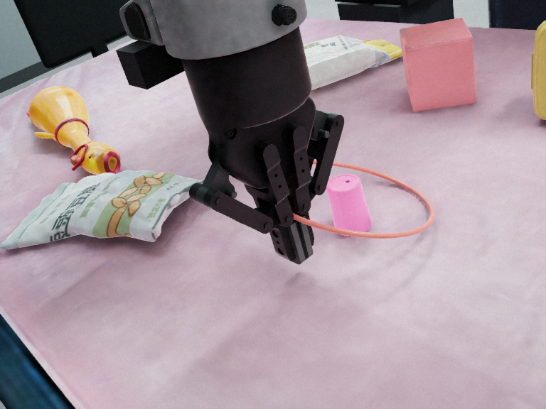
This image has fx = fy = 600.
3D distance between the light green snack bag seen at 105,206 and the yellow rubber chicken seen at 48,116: 28 cm
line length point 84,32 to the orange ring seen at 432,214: 172 cm
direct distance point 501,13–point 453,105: 43 cm
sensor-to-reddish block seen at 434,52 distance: 60 cm
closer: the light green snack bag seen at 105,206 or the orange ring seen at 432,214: the orange ring
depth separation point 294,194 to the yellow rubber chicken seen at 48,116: 37 cm
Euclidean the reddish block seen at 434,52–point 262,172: 30 cm
